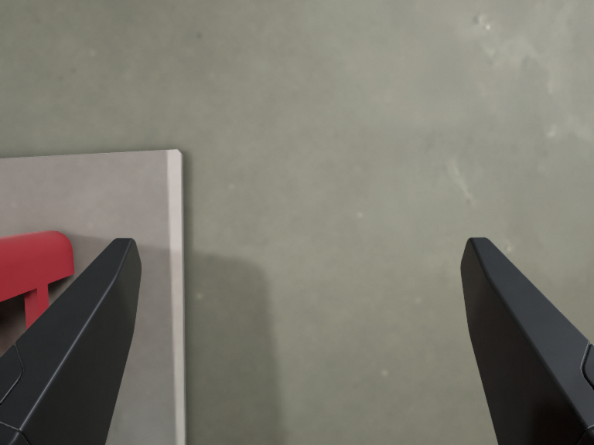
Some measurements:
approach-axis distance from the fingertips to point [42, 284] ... 9.5 in.
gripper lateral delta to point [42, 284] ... Left by 8.7 in.
